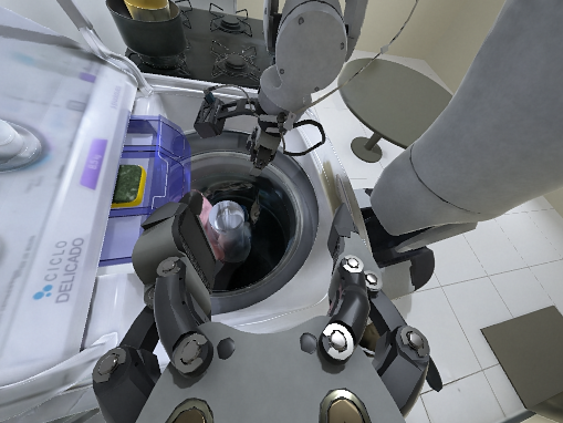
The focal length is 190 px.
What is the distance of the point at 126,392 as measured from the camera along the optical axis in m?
0.055

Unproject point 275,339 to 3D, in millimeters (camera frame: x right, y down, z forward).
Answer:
(-2, 41, 60)

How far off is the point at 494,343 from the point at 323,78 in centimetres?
190.6

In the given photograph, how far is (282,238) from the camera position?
72.5 centimetres

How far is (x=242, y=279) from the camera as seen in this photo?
628mm

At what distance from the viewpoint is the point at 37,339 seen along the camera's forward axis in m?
0.166

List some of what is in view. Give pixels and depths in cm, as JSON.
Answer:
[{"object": "dark door mat", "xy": [503, 342], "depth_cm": 119.3}, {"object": "dark pot", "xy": [138, 31], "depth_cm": 48.7}]

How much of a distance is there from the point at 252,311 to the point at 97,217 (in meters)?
0.247

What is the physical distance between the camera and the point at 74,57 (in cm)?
29.6

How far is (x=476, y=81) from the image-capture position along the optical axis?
0.279 metres

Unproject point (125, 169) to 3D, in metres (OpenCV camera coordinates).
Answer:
(-0.252, -0.067, 0.301)

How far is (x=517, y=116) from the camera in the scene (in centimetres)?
24.2

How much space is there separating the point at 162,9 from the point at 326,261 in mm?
777

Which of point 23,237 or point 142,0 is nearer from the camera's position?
point 23,237

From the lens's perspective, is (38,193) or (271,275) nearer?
(38,193)

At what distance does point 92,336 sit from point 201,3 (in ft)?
5.024

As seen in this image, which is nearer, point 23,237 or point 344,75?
point 23,237

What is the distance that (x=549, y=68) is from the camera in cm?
20.2
